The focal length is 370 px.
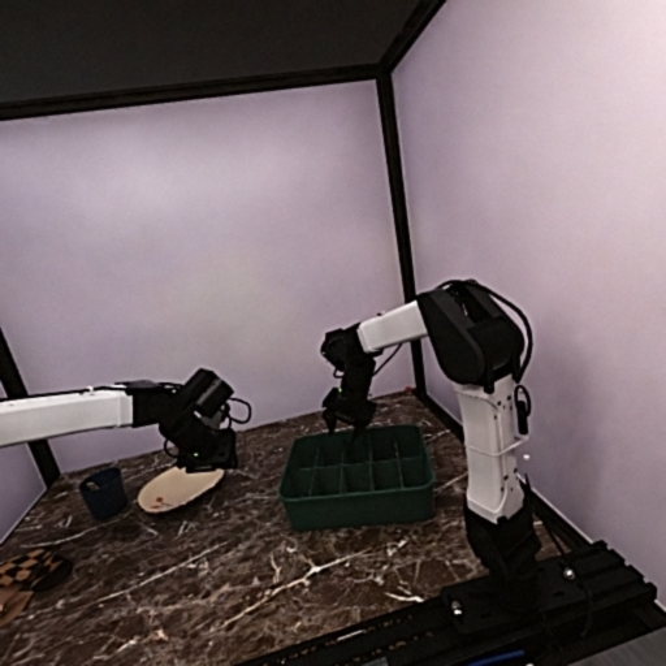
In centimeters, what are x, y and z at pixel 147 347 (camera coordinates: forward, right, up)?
(110.0, -54.9, -4.4)

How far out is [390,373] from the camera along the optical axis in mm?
1274

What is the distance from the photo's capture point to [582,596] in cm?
51.4

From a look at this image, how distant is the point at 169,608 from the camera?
62.3 centimetres

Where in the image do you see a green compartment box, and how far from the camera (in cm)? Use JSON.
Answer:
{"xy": [323, 489], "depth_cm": 82.6}

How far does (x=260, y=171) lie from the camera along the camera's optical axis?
1.051m

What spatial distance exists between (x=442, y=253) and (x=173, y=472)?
91.4 centimetres

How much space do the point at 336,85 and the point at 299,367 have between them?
0.830 metres

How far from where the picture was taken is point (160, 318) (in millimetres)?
1088

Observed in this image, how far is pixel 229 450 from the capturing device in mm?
672

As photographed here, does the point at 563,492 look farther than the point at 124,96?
No

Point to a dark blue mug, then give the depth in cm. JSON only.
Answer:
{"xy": [117, 498], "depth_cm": 87.7}

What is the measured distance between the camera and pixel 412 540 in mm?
671

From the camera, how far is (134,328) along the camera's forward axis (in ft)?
3.546

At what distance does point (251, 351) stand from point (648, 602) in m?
1.002

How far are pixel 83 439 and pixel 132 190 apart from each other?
2.446 feet

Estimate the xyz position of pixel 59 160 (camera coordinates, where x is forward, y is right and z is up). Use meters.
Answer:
(0.954, -0.703, 0.442)

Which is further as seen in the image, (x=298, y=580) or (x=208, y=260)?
(x=208, y=260)

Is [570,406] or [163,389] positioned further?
[570,406]
